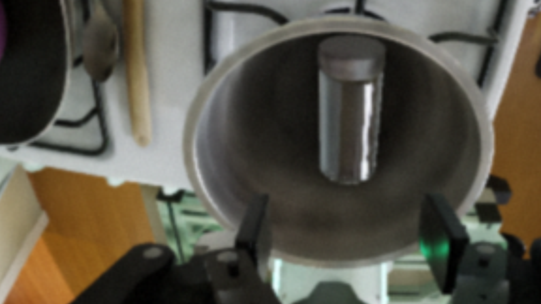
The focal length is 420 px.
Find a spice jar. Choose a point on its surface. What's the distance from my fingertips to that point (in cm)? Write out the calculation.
Where the fingertips would meet: at (345, 212), depth ≈ 15.5 cm
Spice jar: at (342, 106), depth ≈ 26.3 cm
Forward = object depth − fingertip depth = 26.3 − 15.5 = 10.8 cm
Right of the fingertips ≈ 0.5 cm
Down from the fingertips ≈ -4.2 cm
Straight-line distance = √(forward² + right² + down²) = √(10.8² + 0.5² + (-4.2)²) = 11.6 cm
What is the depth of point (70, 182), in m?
1.705
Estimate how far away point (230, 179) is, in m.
0.276
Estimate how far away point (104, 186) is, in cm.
170.2
